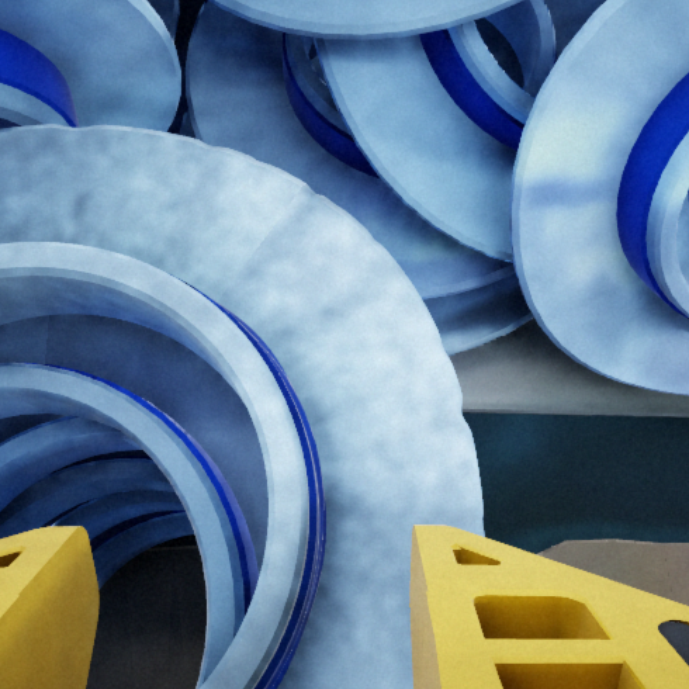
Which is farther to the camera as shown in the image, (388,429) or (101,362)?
(101,362)

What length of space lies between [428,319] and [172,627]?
138 mm

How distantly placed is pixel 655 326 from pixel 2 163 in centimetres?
16.5

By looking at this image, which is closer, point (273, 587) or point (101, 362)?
point (273, 587)

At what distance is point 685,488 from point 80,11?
0.21m

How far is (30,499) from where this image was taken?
0.554ft

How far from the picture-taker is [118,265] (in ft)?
0.38

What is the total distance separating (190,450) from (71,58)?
0.11 meters

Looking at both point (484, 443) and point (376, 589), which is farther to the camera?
point (484, 443)

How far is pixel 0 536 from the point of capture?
0.556 feet

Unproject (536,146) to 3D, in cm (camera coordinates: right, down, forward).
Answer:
(4.2, -4.4, 18.1)

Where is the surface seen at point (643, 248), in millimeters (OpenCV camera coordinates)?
(69, -22, 190)

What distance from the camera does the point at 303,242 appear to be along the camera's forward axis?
13.6 cm

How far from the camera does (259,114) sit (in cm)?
24.0

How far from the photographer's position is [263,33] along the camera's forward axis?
0.25 m

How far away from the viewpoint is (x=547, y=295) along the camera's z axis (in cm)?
20.5

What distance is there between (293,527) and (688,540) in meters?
0.17

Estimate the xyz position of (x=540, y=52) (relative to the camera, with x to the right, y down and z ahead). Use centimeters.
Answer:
(5.3, -7.9, 22.5)

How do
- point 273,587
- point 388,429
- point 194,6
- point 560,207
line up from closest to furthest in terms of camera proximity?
point 273,587, point 388,429, point 560,207, point 194,6

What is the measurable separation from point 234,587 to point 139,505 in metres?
0.07

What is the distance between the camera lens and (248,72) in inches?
9.61

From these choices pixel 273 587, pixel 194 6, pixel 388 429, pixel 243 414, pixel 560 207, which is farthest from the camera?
pixel 194 6

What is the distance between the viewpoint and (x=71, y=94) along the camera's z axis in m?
0.20
